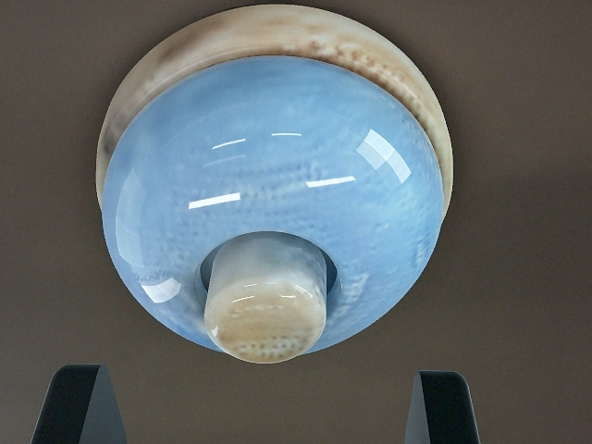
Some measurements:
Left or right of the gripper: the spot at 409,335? Right.
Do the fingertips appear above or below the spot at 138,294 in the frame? Below.
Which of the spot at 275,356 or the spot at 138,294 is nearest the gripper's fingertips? The spot at 275,356.
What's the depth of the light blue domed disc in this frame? 3.8 in.
